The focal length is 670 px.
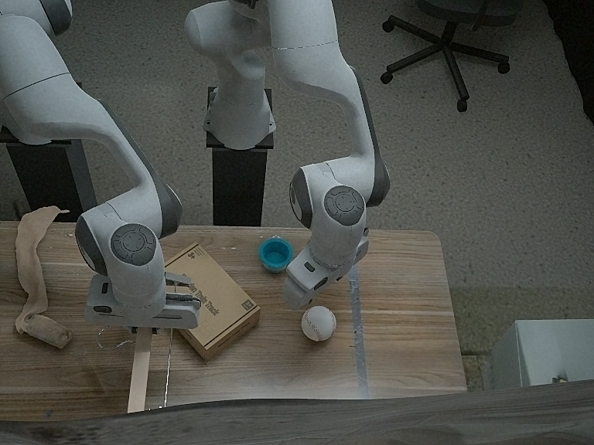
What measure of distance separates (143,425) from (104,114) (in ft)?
2.453

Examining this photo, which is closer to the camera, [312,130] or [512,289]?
[512,289]

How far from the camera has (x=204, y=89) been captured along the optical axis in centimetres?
297.2

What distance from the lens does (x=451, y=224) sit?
8.790 feet

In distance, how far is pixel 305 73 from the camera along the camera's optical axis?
3.560ft

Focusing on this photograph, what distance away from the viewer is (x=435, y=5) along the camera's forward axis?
2.691 metres

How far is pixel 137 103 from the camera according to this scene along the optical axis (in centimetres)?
288.7

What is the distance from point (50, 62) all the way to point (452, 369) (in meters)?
0.979

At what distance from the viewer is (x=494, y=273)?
2.566 meters

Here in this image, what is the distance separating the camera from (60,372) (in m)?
1.333

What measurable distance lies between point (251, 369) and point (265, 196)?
1.358m

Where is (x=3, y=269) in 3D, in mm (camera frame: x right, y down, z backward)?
(-633, 101, -1449)

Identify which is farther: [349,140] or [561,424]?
[349,140]

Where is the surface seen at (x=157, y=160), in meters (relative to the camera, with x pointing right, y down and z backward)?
(-0.565, -0.252, -2.721)

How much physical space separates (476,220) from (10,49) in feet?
6.766

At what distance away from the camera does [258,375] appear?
1.368 m

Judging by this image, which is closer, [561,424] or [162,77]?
[561,424]
